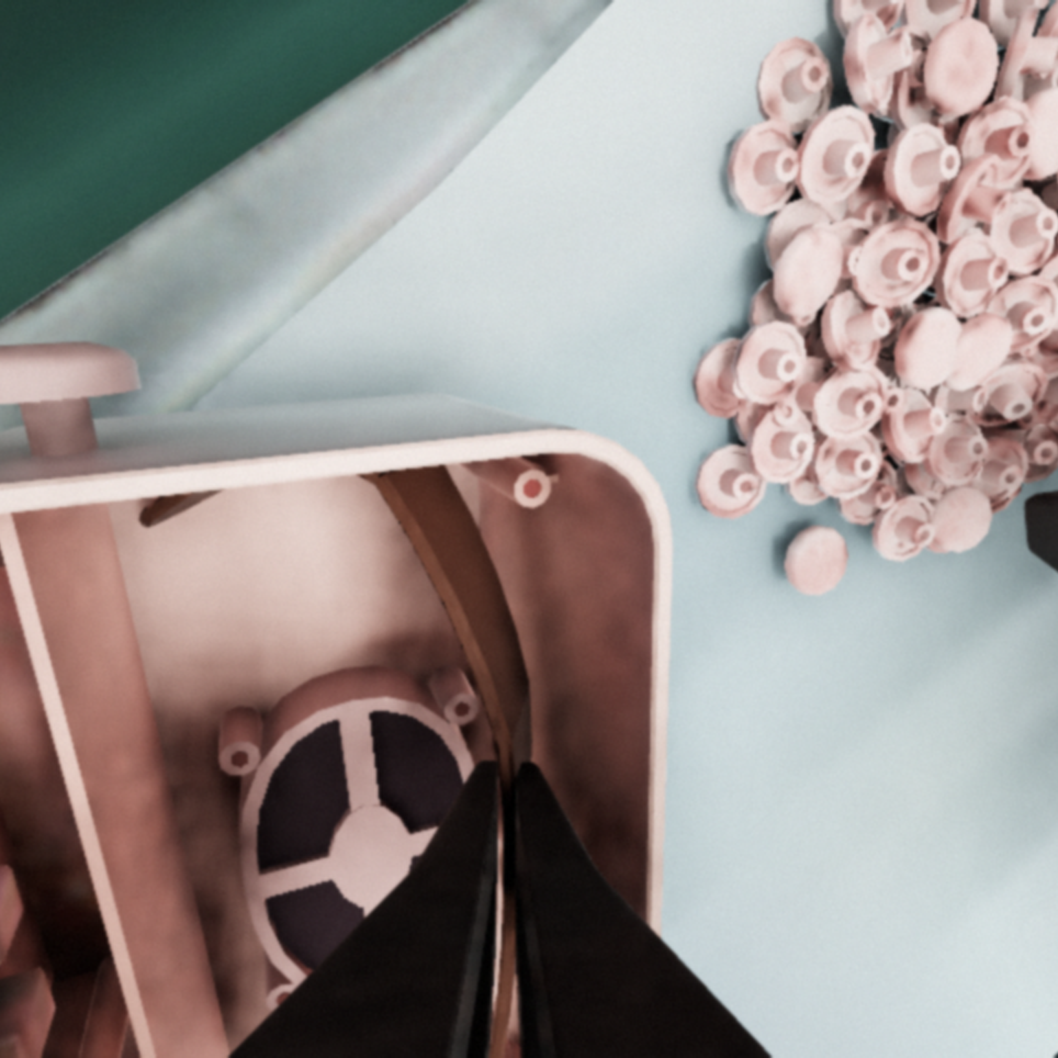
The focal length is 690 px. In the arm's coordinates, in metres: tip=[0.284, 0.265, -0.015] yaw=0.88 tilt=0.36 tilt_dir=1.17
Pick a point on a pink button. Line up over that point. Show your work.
Pink button: at (788, 74)
Going straight down, the gripper lands at: (455, 695)
Error right in the picture ≈ 0.066 m
Error up in the picture ≈ 0.116 m
Picture right, in the arm's axes = (cos(yaw), sin(yaw)) = (cos(0.88), sin(0.88)) = (0.637, 0.771)
Picture up, in the arm's axes = (-sin(yaw), cos(yaw)) = (-0.771, 0.637)
Move = error right · picture right + error up · picture up = 0.066 · (0.637, 0.771) + 0.116 · (-0.771, 0.637) = (-0.047, 0.125) m
Goal = tip + move = (0.284, 0.265) + (-0.047, 0.125) = (0.237, 0.390) m
Distance to move = √((-0.047)² + 0.125²) = 0.134 m
Lined up to begin with (within 0.02 m)? 0.134 ≥ 0.02, so no
